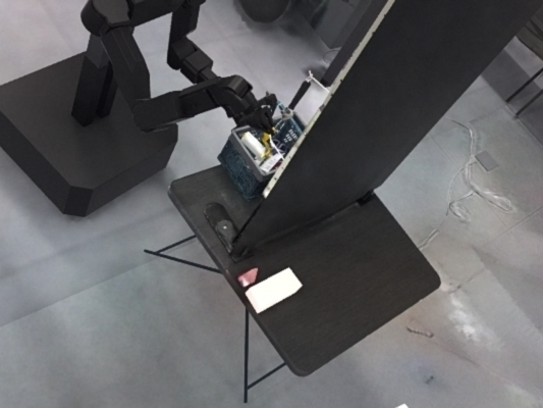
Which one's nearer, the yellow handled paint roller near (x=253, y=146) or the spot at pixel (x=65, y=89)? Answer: The yellow handled paint roller near (x=253, y=146)
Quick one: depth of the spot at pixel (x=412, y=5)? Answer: ~1.29 m
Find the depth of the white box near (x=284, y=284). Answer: ~2.01 m
